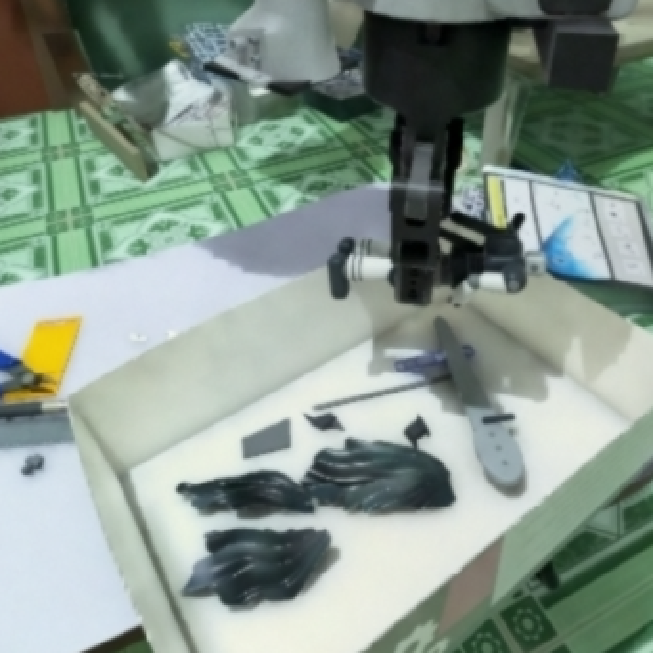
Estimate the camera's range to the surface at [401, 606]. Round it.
35 centimeters

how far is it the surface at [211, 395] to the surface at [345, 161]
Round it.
91 centimeters

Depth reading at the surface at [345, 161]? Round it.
124 centimeters

